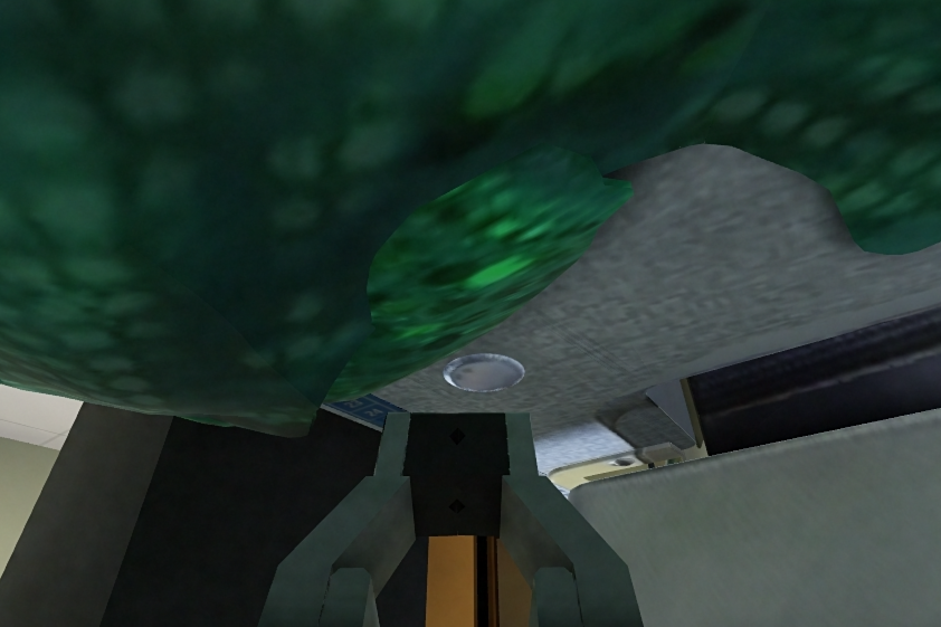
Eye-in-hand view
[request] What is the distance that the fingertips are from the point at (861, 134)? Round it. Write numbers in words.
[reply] Nine centimetres.
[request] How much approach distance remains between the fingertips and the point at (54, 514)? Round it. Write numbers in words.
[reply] Seven centimetres.
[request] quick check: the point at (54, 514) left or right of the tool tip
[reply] Left.
